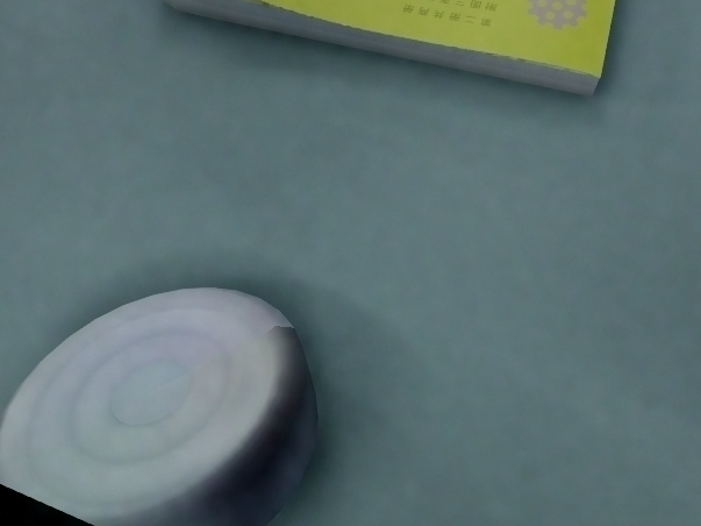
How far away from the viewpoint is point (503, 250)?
0.694 ft

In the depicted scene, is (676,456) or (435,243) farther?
(435,243)

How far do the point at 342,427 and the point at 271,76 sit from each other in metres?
0.136

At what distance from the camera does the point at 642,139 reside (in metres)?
0.220

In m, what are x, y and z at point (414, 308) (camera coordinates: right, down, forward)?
(0.021, 0.015, 0.208)

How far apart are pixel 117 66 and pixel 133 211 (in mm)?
68

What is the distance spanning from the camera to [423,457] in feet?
0.631

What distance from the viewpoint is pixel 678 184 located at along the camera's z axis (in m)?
0.212

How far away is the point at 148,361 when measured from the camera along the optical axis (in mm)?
178

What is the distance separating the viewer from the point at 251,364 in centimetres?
17.0

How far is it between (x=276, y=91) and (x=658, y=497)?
0.189 metres

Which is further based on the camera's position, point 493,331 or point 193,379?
point 493,331

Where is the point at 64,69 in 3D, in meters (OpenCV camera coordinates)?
(-0.116, -0.079, 0.262)

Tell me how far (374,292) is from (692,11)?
0.568ft

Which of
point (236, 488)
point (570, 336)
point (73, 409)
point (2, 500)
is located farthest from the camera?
point (570, 336)

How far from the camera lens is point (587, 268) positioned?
0.206 metres

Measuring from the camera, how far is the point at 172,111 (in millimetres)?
248

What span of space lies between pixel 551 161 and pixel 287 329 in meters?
0.113

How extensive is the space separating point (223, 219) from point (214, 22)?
0.302ft

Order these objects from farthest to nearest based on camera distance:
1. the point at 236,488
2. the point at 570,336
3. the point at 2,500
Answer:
the point at 570,336
the point at 236,488
the point at 2,500

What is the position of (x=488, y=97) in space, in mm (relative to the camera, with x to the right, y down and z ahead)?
(53, -64, 234)

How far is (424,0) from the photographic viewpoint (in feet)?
0.766
